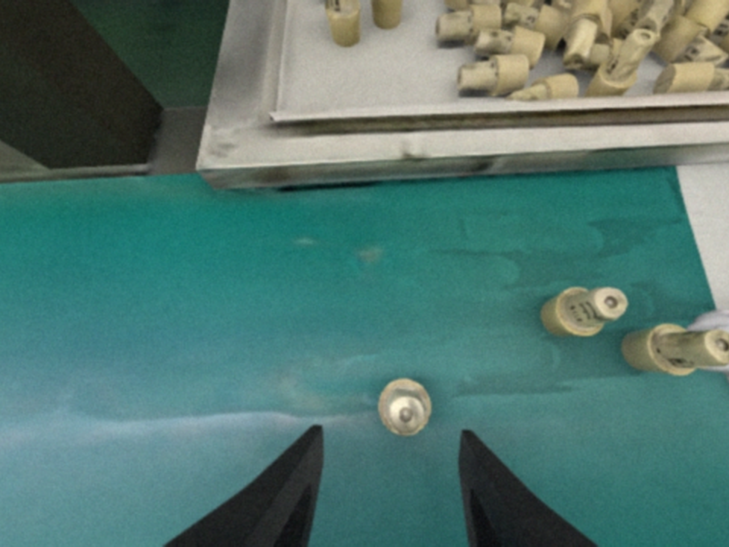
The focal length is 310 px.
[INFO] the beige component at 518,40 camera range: 18.0cm.
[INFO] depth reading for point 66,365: 17.4cm.
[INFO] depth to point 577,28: 16.8cm.
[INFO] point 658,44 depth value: 18.3cm.
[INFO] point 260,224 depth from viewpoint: 18.6cm.
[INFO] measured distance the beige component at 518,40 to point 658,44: 9.5cm.
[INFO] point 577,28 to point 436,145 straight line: 10.9cm.
